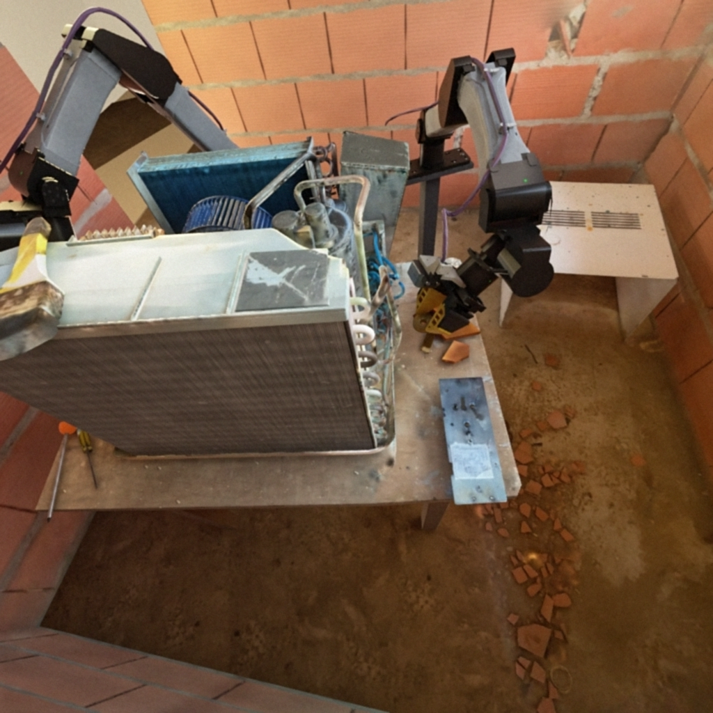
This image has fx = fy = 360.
Query: How far away does the dirty brush @ column 36, row 317 sit from the point where this was shot?
A) 5.9 inches
B) 11.3 inches
Result: B) 11.3 inches
Query: The compressor @ column 317, row 230 is how far from the camera?
A) 17.1 inches
B) 34.8 inches
C) 71.0 inches
Result: A) 17.1 inches
Query: Depth check: which is nearer the camera, the point at column 7, row 614 or the metal bracket plate @ column 461, row 404?
A) the point at column 7, row 614
B) the metal bracket plate @ column 461, row 404
Result: B) the metal bracket plate @ column 461, row 404
